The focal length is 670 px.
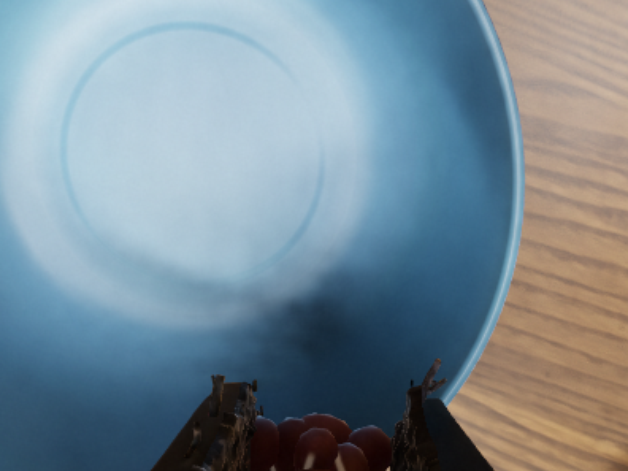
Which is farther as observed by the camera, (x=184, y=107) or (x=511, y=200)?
(x=184, y=107)

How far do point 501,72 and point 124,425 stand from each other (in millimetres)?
140

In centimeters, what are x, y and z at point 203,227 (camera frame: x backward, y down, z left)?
(-20.9, -0.3, 3.4)

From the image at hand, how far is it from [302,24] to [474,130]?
0.068m

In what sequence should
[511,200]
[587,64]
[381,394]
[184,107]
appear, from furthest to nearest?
[587,64] → [184,107] → [381,394] → [511,200]

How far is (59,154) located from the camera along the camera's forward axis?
20.6cm

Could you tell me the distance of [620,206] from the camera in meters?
0.244

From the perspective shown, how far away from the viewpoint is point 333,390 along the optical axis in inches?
7.38

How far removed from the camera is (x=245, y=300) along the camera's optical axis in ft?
0.706

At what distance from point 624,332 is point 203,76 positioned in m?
0.182

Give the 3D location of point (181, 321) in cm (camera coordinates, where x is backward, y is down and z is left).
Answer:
(-21.7, 2.7, 4.2)

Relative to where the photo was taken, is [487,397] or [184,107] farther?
[487,397]

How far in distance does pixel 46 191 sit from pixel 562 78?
17.7 centimetres

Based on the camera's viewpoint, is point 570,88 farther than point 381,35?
Yes

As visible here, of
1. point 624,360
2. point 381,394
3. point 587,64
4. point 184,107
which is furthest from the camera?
point 624,360

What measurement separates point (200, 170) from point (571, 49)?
0.135 m

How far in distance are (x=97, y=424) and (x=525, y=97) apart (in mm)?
176

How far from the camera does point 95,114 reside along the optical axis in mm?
202

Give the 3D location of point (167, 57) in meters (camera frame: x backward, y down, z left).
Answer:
(-0.197, -0.052, 0.043)

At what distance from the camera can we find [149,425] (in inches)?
7.70

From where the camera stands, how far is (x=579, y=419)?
266 mm

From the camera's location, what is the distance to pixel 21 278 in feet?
0.685

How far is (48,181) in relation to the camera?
0.683 ft
